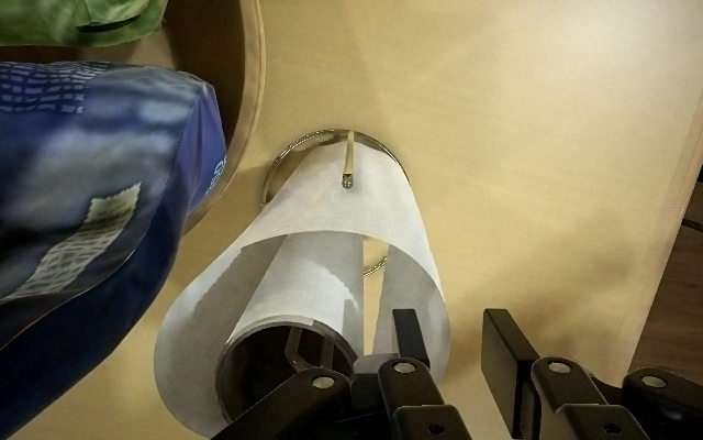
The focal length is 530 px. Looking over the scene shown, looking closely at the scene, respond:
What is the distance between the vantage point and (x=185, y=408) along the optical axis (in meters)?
0.173

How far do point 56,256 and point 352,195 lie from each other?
0.109 metres

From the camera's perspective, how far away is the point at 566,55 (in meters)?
0.410

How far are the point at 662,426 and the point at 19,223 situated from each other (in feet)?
0.749

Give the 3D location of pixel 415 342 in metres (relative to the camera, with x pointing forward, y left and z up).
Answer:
(0.140, -0.017, -0.033)

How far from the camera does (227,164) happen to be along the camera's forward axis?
304 mm

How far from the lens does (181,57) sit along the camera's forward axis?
0.403m

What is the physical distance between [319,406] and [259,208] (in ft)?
1.126

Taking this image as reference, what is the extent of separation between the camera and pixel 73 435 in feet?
1.609

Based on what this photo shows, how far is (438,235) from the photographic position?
44.4 centimetres

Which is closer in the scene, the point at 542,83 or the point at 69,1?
the point at 69,1

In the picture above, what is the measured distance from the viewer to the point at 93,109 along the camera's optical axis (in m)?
0.231

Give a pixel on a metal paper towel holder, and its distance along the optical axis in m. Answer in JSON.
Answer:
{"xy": [349, 164], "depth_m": 0.240}

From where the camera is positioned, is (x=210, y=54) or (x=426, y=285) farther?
(x=210, y=54)

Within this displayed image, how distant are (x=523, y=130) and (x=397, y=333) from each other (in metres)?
0.321

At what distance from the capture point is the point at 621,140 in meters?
0.424

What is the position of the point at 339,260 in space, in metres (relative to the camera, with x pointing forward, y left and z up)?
(0.228, 0.005, -0.017)

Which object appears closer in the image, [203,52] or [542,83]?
[203,52]
